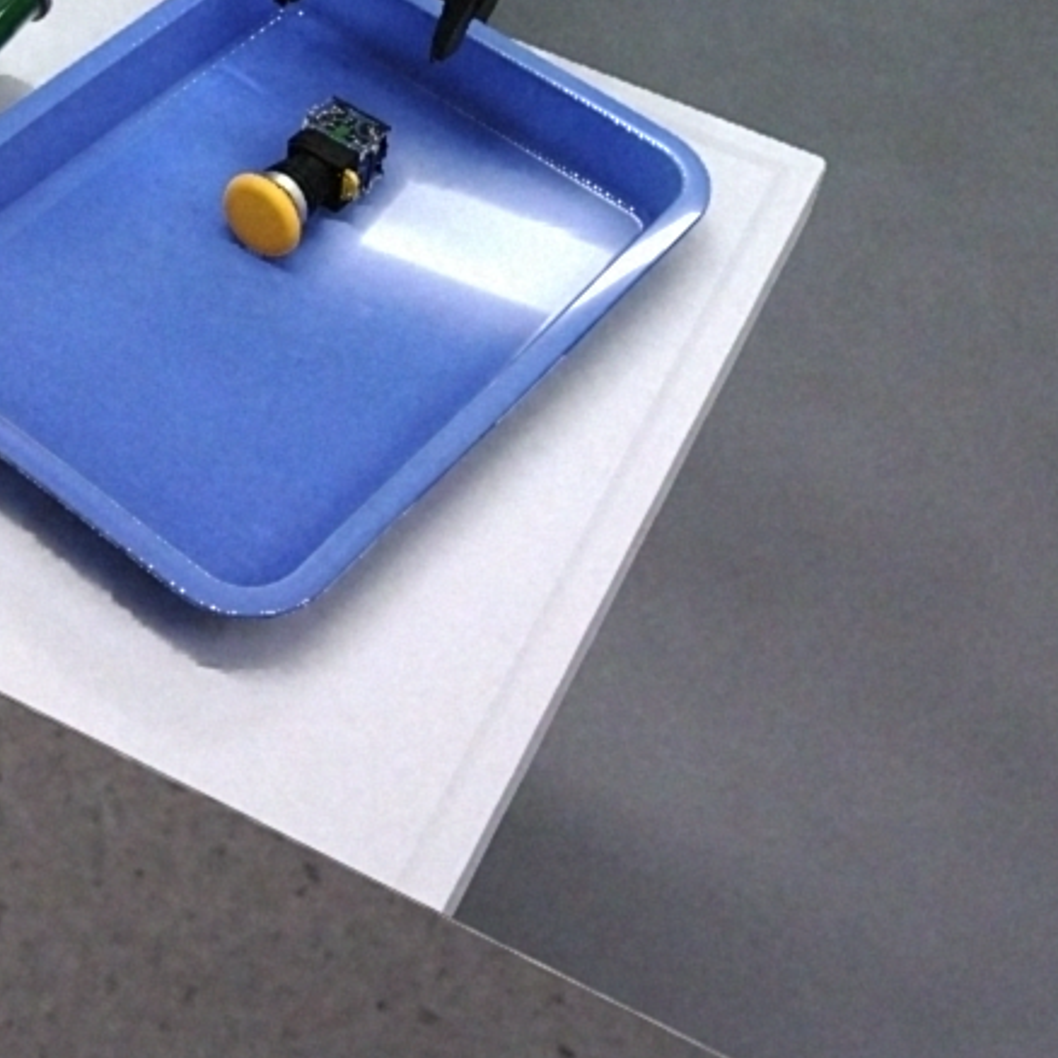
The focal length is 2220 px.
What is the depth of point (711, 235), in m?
0.96
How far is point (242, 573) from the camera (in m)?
0.83
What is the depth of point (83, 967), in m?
0.62
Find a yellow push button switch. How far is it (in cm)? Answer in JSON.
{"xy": [327, 155], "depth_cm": 93.4}
